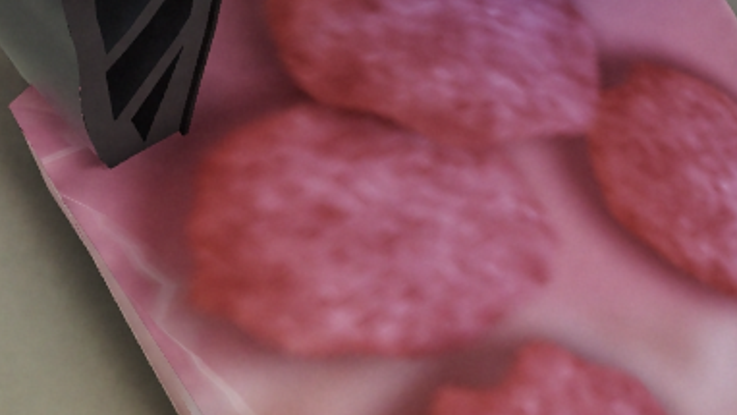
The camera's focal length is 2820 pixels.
Along the viewing direction, how far away is the point at 118,91?
12.4 in

I want to know how far the point at 282,41 is from the point at 218,317.
1.5 in

What is the depth value of the point at 516,26?
13.8 in

Depth reading at the point at 450,230?
13.0 in

How far does the point at 624,263 lie from the point of view of this shot?
13.2 in

